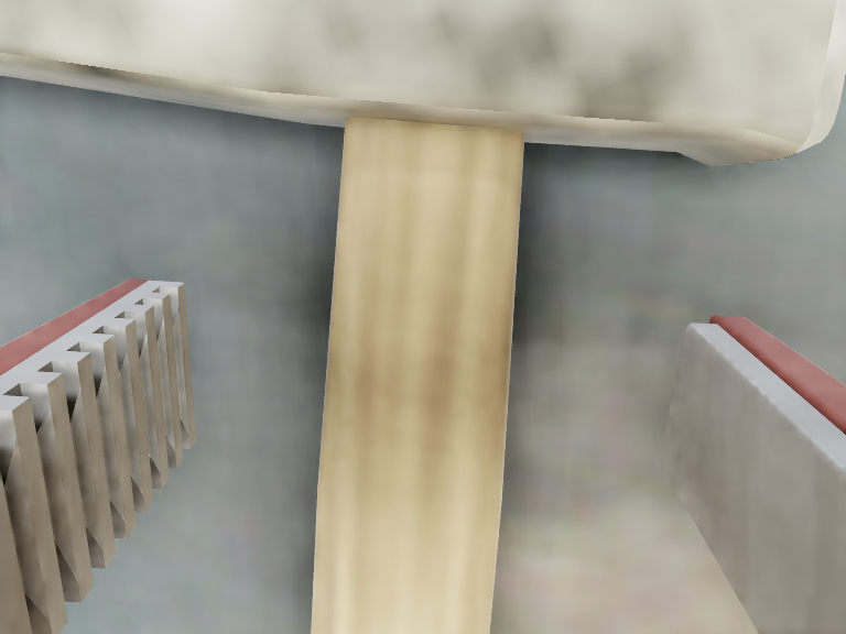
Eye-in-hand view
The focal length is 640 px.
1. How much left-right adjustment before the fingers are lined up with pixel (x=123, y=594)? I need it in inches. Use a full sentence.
With respect to the gripper tips, the lateral displacement of pixel (x=123, y=594) is 2.0 inches left.
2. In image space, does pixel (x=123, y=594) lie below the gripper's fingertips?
Yes.
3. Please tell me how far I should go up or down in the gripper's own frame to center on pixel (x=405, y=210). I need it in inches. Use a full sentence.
The TCP, moving up or down in the gripper's own frame to center on pixel (x=405, y=210), needs to go 0.7 inches up.
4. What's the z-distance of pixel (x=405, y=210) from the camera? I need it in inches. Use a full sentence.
From where the picture was taken, pixel (x=405, y=210) is about 2.9 inches away.
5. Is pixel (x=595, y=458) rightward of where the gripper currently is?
Yes
